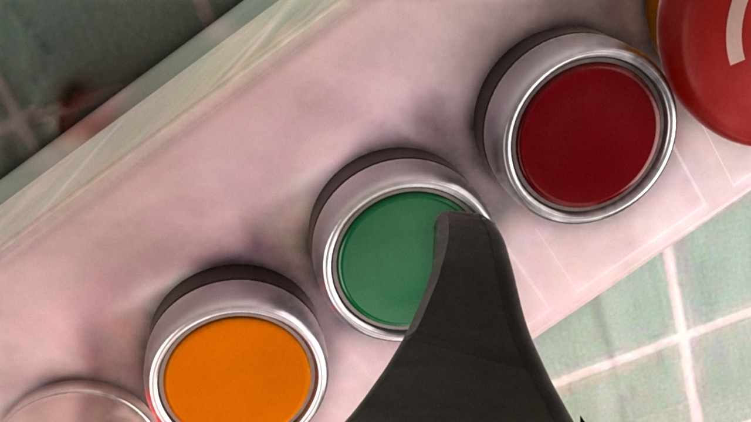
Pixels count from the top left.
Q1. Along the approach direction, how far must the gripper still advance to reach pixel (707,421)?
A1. 3.4 inches.

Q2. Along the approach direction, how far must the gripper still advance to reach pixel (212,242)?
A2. 0.7 inches.

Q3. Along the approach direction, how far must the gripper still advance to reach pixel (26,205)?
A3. 1.1 inches.

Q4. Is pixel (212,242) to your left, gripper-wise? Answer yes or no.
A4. Yes.

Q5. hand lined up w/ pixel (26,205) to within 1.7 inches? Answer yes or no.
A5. No.

